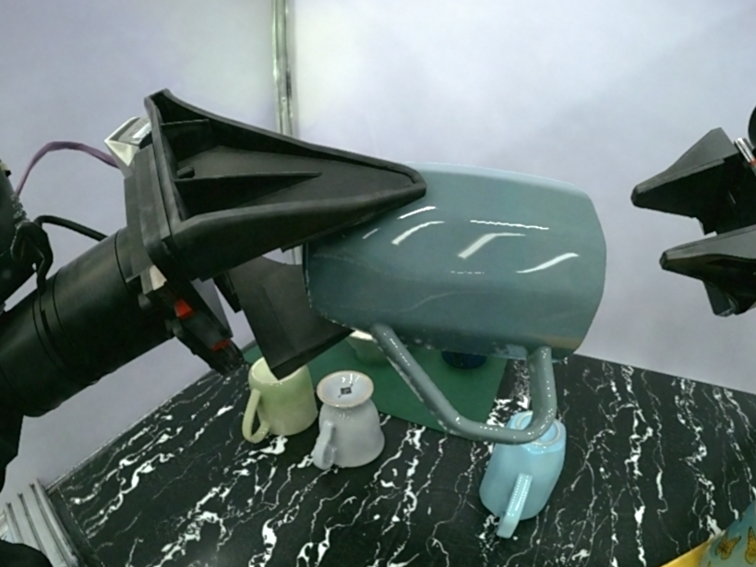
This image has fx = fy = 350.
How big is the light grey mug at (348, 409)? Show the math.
True size ≈ 12.2 cm
Edges: (348, 371), (348, 467)
Size in pixels = 467 - 371 = 96 px
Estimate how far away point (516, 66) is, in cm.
44.7
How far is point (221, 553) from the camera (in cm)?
29.1
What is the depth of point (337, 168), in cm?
11.0
